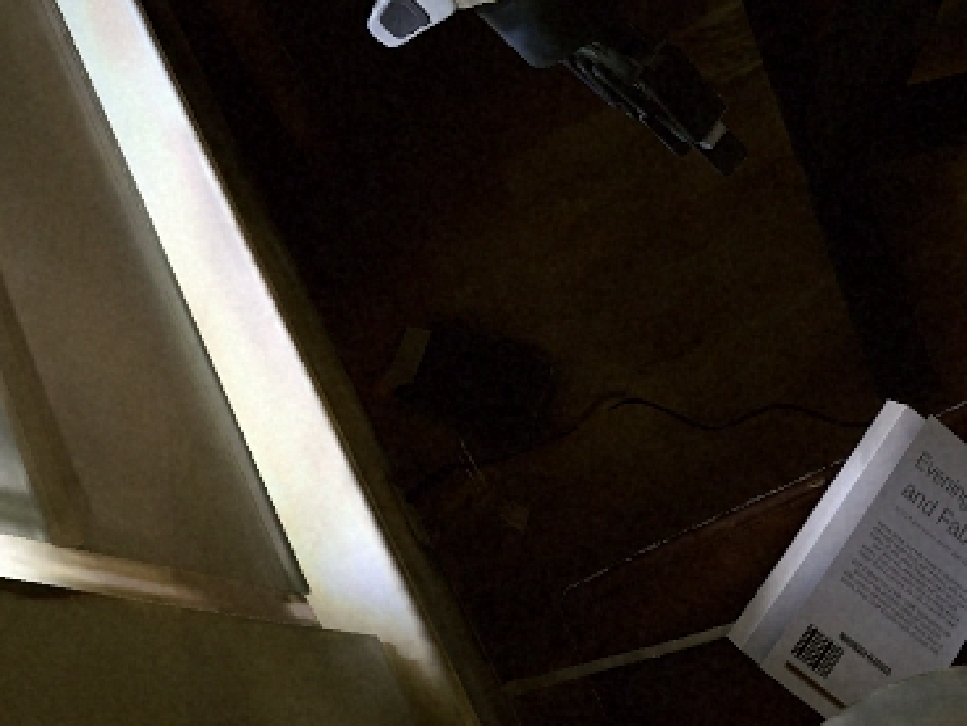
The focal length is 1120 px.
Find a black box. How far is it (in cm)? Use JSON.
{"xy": [499, 386], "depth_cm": 130.8}
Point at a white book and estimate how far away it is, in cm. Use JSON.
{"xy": [839, 577], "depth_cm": 71.6}
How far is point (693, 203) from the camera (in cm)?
143.3
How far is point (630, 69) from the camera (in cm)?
60.4
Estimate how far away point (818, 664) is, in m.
0.709
